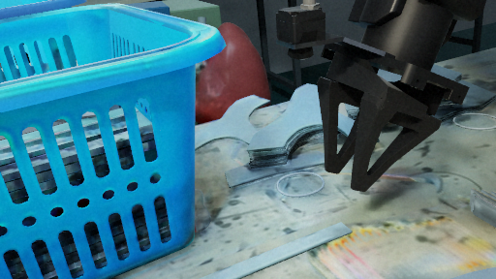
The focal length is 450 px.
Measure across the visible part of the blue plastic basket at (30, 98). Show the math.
True size: about 12.7 cm
Edges: (8, 141), (194, 141)
Size in pixels = 194 - 8 = 186 px
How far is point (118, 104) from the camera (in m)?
0.295
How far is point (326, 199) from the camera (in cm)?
43.5
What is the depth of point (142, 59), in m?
0.273
